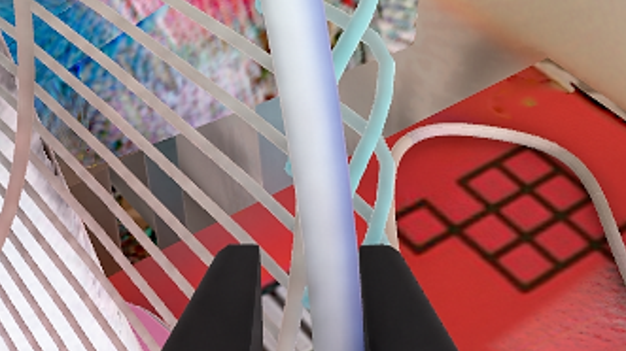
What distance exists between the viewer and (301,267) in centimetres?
13.3

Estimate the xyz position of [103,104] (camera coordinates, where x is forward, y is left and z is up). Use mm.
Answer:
(159, 28, 9)

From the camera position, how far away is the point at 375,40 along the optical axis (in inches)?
4.16

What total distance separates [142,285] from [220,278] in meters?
0.080

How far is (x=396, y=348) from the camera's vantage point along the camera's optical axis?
0.272 feet

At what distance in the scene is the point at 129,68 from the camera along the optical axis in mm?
706

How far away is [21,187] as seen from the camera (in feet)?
0.611

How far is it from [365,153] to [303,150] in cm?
2.3

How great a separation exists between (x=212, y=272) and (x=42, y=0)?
545 mm

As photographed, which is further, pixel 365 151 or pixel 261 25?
pixel 261 25

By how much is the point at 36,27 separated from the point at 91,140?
1.495 feet

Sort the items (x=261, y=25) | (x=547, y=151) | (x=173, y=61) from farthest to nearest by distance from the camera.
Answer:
1. (x=261, y=25)
2. (x=547, y=151)
3. (x=173, y=61)

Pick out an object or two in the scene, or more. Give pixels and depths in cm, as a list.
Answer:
- power cord [596,199]: 63.9 cm

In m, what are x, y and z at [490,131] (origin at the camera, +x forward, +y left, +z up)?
(0.676, -0.099, 0.025)

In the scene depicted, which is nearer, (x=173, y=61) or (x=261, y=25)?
(x=173, y=61)

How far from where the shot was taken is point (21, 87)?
0.170m

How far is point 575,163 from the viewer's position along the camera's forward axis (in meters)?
0.659

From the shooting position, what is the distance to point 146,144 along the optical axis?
0.506 feet
